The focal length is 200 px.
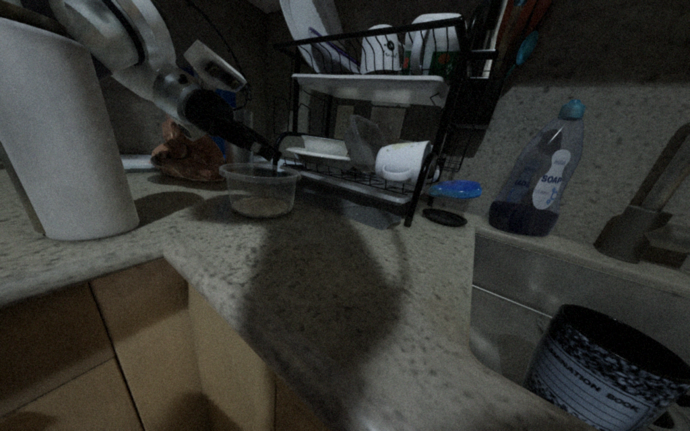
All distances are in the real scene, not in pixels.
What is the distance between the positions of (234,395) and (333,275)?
25.9 cm

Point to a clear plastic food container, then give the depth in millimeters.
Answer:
(273, 182), 322 millimeters

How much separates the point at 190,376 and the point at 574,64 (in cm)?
98.2

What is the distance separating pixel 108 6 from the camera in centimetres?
26.8

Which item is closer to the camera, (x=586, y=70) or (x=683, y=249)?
(x=683, y=249)

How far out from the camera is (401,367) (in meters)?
0.15

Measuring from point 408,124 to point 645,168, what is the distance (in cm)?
49.9

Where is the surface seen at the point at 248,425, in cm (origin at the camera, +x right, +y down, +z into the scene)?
(-14.1, 31.0, 29.6)

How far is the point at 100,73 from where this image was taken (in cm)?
28.7

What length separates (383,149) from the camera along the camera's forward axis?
0.44 metres

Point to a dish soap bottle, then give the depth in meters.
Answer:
(552, 153), 0.401 meters

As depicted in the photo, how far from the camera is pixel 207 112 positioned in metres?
0.37

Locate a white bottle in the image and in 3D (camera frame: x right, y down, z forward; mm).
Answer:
(60, 177), at (-288, -38, 203)

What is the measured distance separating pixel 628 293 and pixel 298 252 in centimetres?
60.3

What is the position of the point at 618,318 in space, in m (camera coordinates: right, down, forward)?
(0.524, 0.198, 0.384)

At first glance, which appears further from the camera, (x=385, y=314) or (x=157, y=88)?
(x=157, y=88)

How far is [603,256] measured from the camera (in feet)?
1.35

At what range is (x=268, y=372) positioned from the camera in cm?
21.9

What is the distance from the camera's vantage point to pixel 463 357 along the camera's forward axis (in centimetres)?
16.1

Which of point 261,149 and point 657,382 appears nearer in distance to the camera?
point 657,382
